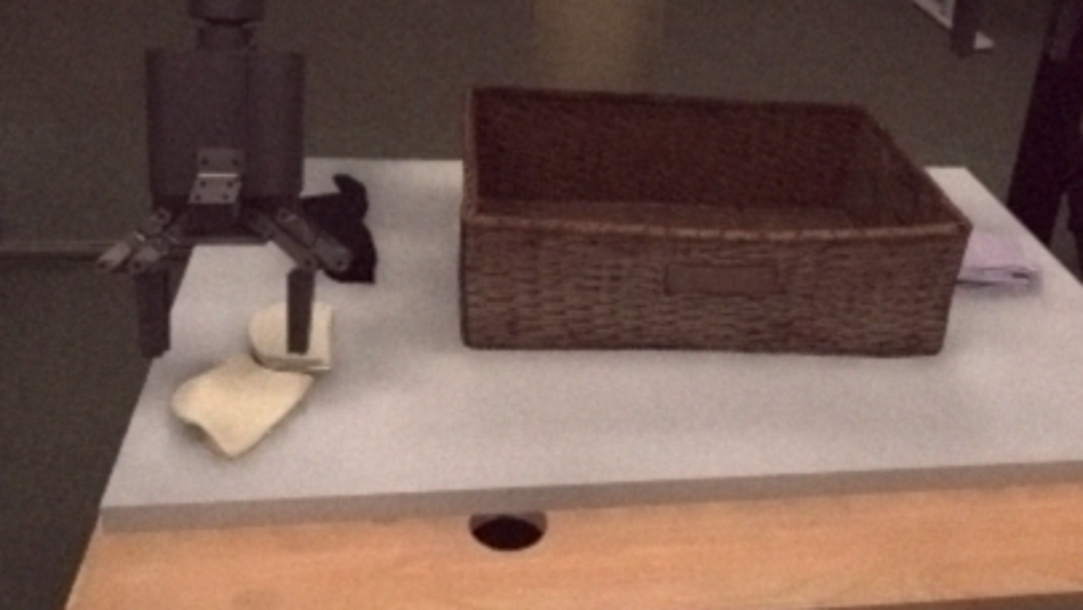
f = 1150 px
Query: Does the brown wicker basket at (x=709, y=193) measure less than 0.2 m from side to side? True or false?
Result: false
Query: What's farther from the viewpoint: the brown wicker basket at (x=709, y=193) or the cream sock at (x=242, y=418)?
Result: the brown wicker basket
